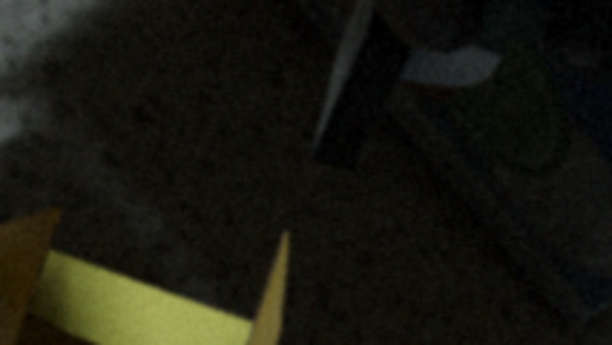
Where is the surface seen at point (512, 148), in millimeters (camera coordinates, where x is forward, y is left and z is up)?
(572, -70, 8)

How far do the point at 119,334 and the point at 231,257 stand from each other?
242 millimetres

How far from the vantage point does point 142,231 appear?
596 millimetres

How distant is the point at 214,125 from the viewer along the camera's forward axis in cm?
61.6

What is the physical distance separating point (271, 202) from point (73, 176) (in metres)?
0.07

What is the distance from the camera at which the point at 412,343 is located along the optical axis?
0.60 metres

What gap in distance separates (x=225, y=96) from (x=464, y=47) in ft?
1.34

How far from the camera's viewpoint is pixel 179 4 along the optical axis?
0.63m

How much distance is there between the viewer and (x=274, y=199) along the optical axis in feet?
2.00

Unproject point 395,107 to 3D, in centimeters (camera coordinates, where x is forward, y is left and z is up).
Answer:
(62.2, -3.3, 2.4)

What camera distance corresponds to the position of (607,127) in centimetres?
51.9

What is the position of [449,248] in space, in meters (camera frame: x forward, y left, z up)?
(0.616, -0.052, -0.028)

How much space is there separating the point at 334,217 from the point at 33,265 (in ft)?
0.91

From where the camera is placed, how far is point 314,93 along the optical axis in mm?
629

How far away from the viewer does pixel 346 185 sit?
61.8 cm

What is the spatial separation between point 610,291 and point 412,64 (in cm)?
35.9

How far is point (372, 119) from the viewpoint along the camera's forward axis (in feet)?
0.78
